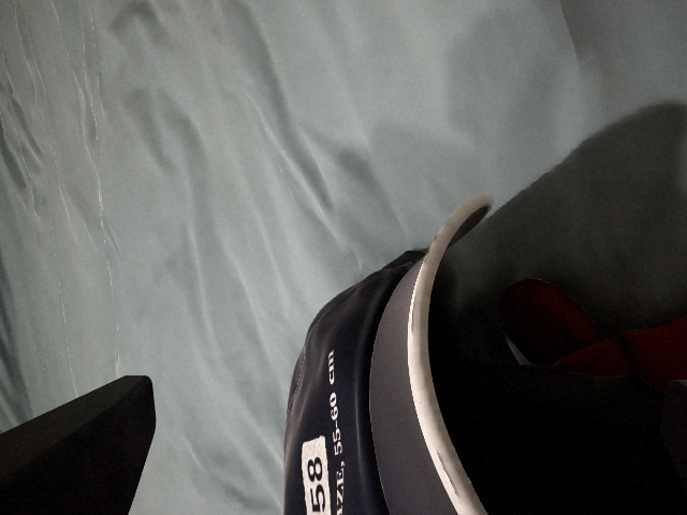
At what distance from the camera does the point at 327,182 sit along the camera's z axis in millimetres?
349

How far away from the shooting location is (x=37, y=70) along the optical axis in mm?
846

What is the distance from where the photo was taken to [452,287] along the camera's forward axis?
1.003 feet

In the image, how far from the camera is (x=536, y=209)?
0.227 m

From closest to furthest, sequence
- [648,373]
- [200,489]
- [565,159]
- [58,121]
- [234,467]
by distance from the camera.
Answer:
1. [648,373]
2. [565,159]
3. [234,467]
4. [200,489]
5. [58,121]

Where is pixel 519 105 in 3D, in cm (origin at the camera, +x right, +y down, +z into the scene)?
(6.1, -5.3, 21.9)

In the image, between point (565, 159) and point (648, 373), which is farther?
point (565, 159)

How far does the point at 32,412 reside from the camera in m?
1.157

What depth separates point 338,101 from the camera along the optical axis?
0.323 meters

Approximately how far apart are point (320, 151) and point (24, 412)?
3.468 feet

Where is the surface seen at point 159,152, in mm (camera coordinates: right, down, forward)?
(-154, -88, 534)

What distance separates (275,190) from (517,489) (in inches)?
9.98

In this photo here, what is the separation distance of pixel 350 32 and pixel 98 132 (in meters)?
0.415

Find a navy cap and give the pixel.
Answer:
[347,443]

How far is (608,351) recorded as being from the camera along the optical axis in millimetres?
190

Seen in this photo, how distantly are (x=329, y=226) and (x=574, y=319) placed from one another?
0.183 metres

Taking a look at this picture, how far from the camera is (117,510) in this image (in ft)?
0.306

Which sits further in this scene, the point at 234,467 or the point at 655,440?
the point at 234,467
